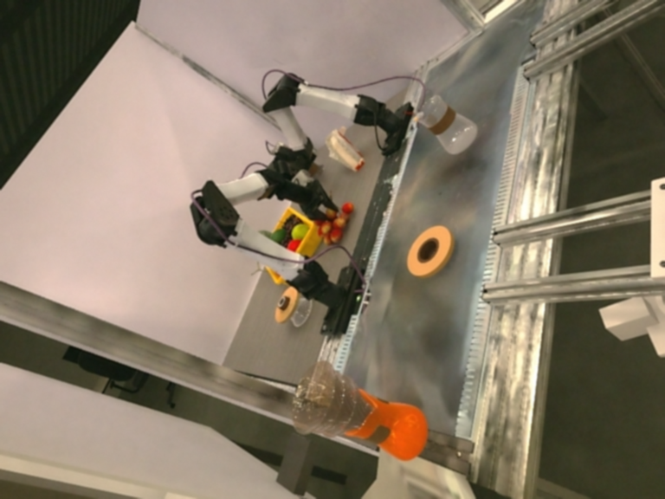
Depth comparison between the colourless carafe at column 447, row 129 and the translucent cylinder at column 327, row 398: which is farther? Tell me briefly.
I'd go with the colourless carafe.
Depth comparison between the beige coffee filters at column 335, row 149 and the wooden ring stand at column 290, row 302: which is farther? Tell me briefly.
I'd go with the beige coffee filters.
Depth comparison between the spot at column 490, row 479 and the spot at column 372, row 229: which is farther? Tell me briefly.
I'd go with the spot at column 372, row 229.
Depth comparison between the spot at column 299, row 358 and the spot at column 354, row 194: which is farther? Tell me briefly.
I'd go with the spot at column 354, row 194.
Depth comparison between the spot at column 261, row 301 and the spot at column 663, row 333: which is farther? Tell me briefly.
I'd go with the spot at column 261, row 301.
